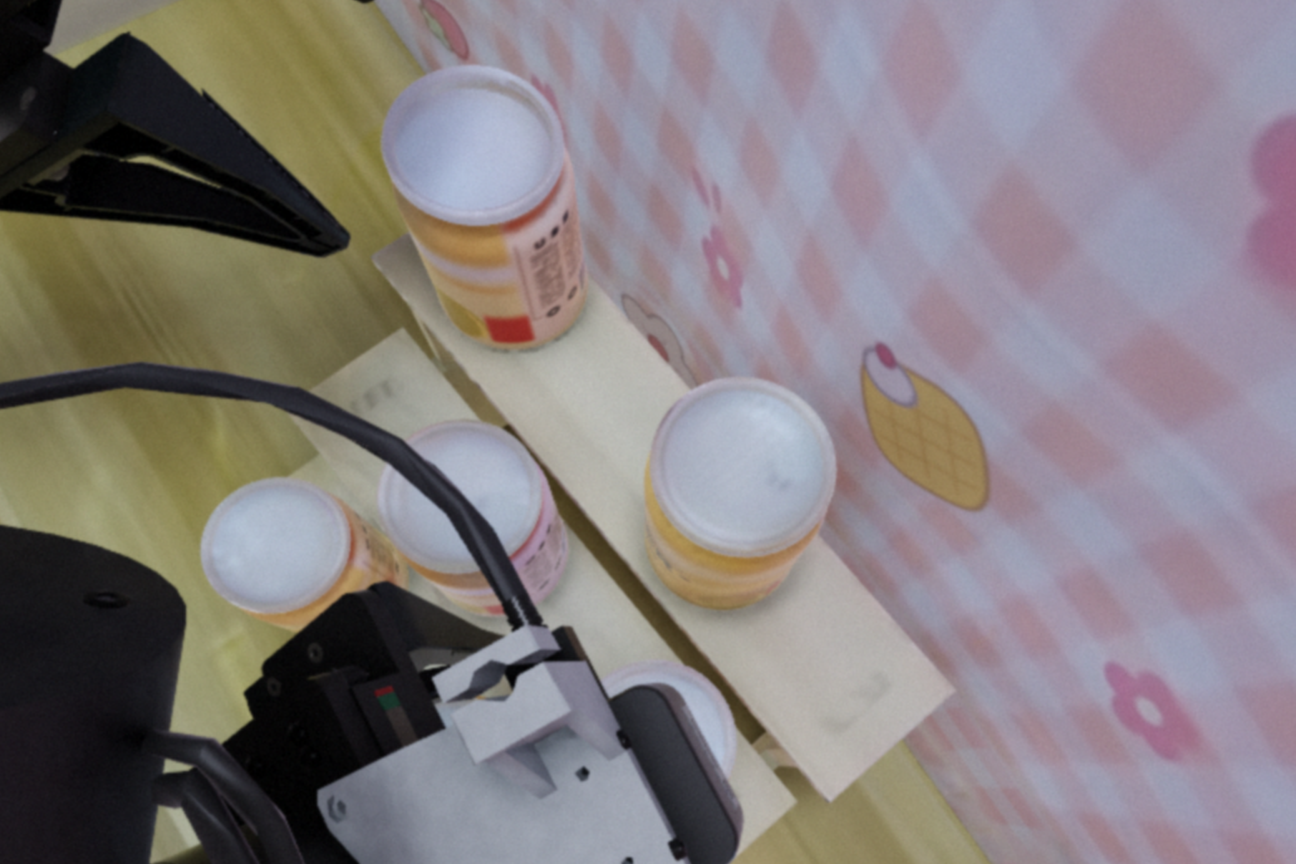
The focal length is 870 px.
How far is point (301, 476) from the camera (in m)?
0.474
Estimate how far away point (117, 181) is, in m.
0.229
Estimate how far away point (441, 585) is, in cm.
34.3
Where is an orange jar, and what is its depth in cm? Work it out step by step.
Pixel: (487, 148)
Opposite edges: (450, 66), (530, 346)
Size in the image = sqrt((530 - 450)^2 + (346 - 66)^2) = 291 px
Actual size ≈ 10.6 cm
Distance from the camera = focal length * actual size / size in the image = 870 * 10.6 / 291 = 31.7 cm
